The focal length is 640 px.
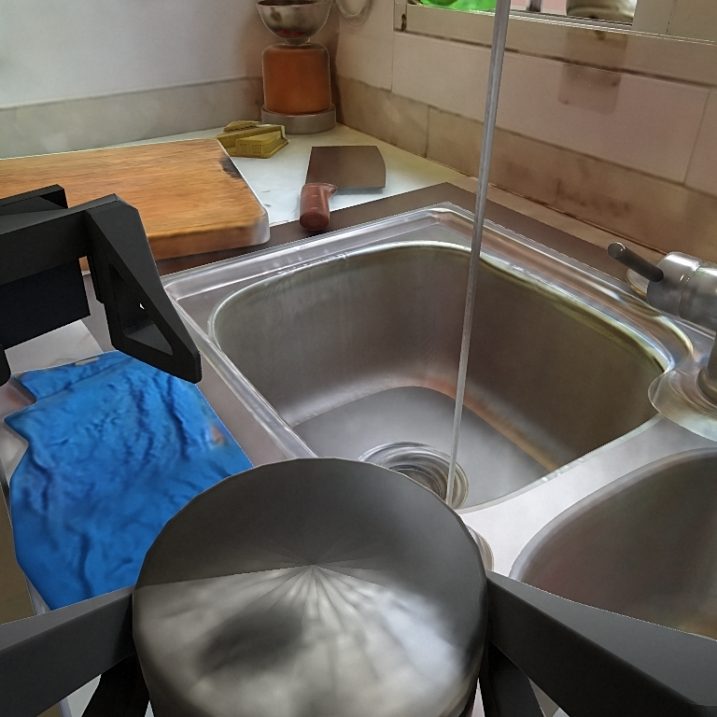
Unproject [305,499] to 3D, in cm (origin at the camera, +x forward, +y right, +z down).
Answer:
(12.3, -1.0, 2.7)

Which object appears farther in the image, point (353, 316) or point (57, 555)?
point (353, 316)

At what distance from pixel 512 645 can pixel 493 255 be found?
1.928 feet

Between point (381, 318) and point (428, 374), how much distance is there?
9.1 cm

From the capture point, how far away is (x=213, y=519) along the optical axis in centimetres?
11.9

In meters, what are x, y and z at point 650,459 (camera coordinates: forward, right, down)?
(0.402, 0.182, 0.063)

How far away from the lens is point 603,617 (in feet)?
0.253

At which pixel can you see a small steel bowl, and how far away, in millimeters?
[276,15], 897 millimeters

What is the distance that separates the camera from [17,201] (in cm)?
25.7

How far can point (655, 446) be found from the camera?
1.352 ft

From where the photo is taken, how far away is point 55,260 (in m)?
0.258

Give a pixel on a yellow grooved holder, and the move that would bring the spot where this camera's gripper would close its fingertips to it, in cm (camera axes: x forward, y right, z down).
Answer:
(244,137), offset (78.7, -15.3, -35.9)

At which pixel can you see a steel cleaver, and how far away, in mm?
(349, 174), 795 mm

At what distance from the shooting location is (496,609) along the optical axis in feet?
0.331

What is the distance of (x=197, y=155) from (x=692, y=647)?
0.821 meters

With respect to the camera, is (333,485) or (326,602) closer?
(326,602)

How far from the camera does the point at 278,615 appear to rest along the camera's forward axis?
0.101 metres

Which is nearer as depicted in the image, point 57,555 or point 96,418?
point 57,555

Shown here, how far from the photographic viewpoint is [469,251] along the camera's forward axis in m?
0.662

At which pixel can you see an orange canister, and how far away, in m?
[290,77], 0.928 m

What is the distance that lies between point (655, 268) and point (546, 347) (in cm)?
20.2
